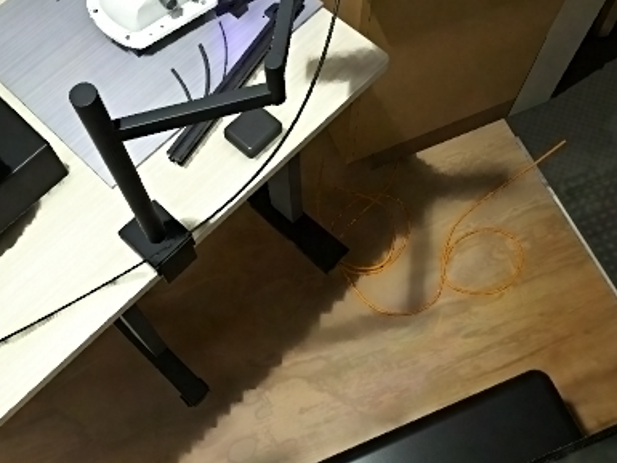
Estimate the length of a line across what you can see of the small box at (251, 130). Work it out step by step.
Physical size ≈ 7.2 cm
Edge pixels: (236, 147), (269, 113)
Apparent size = √((269 − 236)² + (147 − 113)²) = 47 px
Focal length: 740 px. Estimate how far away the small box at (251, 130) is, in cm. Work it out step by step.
Depth = focal length × physical size ÷ apparent size = 740 × 7.2 ÷ 47 = 113.4 cm
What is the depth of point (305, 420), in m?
1.737
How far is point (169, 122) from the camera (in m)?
0.784
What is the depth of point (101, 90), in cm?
117.0
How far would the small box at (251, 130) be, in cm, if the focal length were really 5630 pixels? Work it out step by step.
Depth = focal length × physical size ÷ apparent size = 5630 × 7.2 ÷ 47 = 862.5 cm
